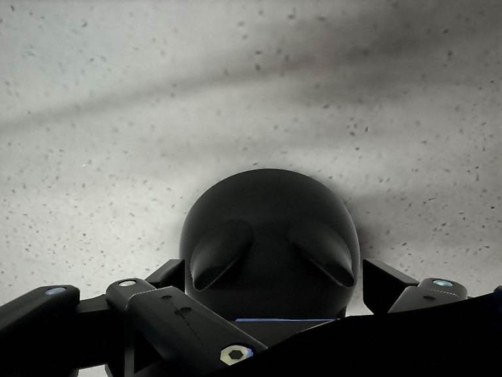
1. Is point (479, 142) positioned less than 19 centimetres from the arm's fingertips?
Yes
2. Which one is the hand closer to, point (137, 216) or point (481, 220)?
Point (137, 216)
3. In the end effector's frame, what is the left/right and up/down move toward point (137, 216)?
8.7 centimetres to the left and 2.6 centimetres up
